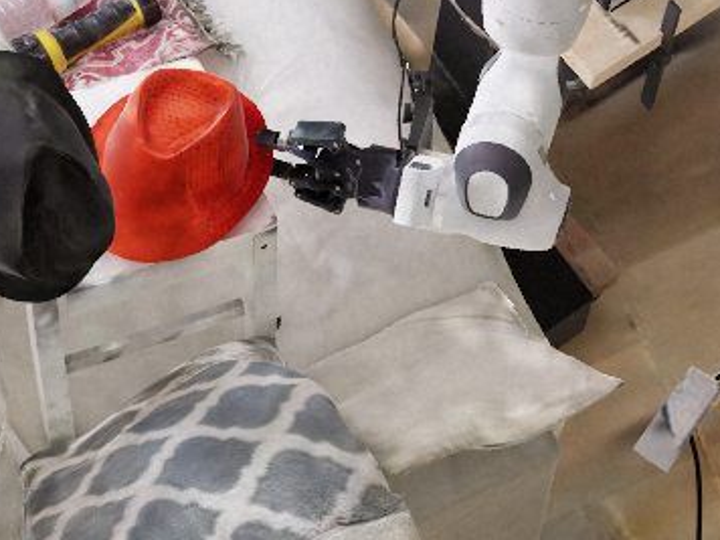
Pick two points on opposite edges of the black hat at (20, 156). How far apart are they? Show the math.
True size: about 26.8 cm
Endpoints: (20, 53), (20, 300)
Size in pixels = 300 - 53 = 247 px
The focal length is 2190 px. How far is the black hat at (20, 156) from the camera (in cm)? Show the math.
Distance = focal length * true size / size in pixels = 2190 * 26.8 / 247 = 237.6 cm
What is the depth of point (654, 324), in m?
3.236
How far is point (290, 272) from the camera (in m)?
2.711
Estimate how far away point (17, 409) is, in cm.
260.8
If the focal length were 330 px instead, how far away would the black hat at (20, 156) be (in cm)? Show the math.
Distance = focal length * true size / size in pixels = 330 * 26.8 / 247 = 35.8 cm
